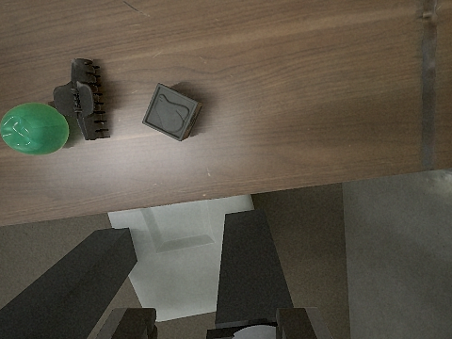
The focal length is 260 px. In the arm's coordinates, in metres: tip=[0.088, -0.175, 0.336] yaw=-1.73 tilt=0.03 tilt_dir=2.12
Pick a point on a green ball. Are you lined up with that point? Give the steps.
Green ball: at (46, 136)
Where the gripper would land: (230, 166)
Error right in the picture ≈ -0.225 m
Error up in the picture ≈ 0.050 m
Picture right, in the arm's axes = (cos(yaw), sin(yaw)) = (cos(-1.73), sin(-1.73)) = (-0.159, -0.987)
Picture up, in the arm's axes = (-sin(yaw), cos(yaw)) = (0.987, -0.159)
Move = error right * picture right + error up * picture up = -0.225 * (-0.159, -0.987) + 0.050 * (0.987, -0.159) = (0.085, 0.214) m
New position = tip + move = (0.088, -0.175) + (0.085, 0.214) = (0.173, 0.039) m
Length of the move = sqrt(0.085^2 + 0.214^2) = 0.230 m
Lined up (within 0.02 m)? 0.230 >= 0.02, so no
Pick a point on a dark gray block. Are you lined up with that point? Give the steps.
Dark gray block: at (185, 110)
Where the gripper would land: (230, 166)
Error right in the picture ≈ -0.053 m
Error up in the picture ≈ 0.081 m
Picture right, in the arm's axes = (cos(yaw), sin(yaw)) = (cos(-1.73), sin(-1.73)) = (-0.159, -0.987)
Picture up, in the arm's axes = (-sin(yaw), cos(yaw)) = (0.987, -0.159)
Move = error right * picture right + error up * picture up = -0.053 * (-0.159, -0.987) + 0.081 * (0.987, -0.159) = (0.088, 0.039) m
New position = tip + move = (0.088, -0.175) + (0.088, 0.039) = (0.176, -0.136) m
Length of the move = sqrt(0.088^2 + 0.039^2) = 0.096 m
Lined up (within 0.02 m)? 0.096 >= 0.02, so no
